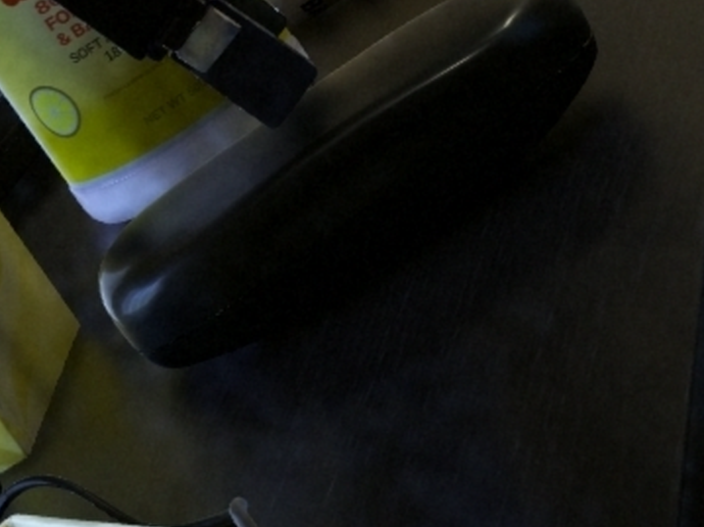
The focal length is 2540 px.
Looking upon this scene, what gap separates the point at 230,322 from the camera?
739 mm

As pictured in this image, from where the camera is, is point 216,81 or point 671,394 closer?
point 671,394

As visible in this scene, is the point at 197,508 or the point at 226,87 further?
the point at 226,87

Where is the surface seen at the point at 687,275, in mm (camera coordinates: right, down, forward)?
(80, 3, 602)

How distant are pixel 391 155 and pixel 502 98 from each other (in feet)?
0.118

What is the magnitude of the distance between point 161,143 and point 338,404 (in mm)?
312

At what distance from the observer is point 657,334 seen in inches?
22.89

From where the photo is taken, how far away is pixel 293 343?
73.6 cm

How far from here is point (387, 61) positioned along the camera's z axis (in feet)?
2.455

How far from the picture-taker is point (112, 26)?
0.680 m

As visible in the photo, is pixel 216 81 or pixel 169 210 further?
pixel 169 210

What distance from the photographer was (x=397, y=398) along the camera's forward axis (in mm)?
646

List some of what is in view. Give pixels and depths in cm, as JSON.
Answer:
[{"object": "glasses case", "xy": [393, 179], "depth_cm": 73.0}]

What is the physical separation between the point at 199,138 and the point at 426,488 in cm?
39.8

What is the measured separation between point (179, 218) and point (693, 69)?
15.7cm

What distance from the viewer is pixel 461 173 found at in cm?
73.2

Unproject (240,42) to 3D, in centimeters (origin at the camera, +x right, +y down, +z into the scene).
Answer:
(-3.1, -6.2, 71.1)

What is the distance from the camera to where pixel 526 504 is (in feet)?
1.783
